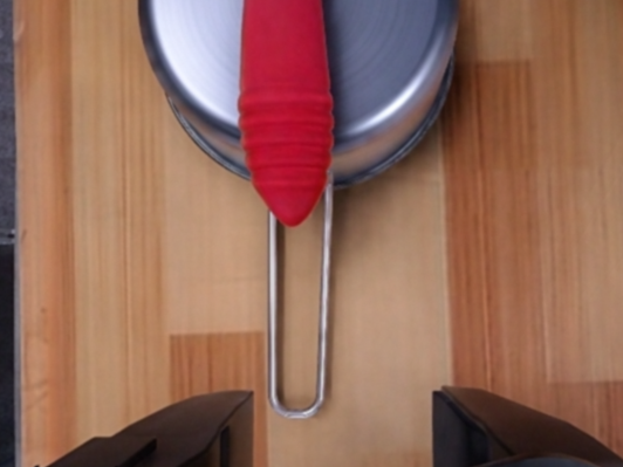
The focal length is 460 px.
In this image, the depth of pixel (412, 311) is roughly 15 cm.
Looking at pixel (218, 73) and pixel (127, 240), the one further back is pixel (127, 240).
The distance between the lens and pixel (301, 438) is 15 cm.
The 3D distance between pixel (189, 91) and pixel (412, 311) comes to 9 cm.
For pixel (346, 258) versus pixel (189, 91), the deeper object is pixel (346, 258).
